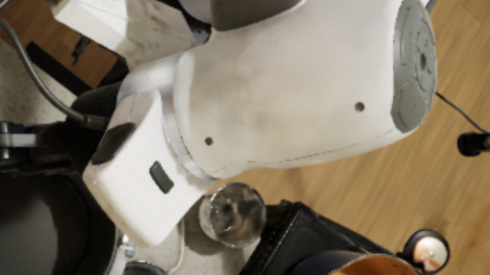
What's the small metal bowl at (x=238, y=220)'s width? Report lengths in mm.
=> 111 millimetres
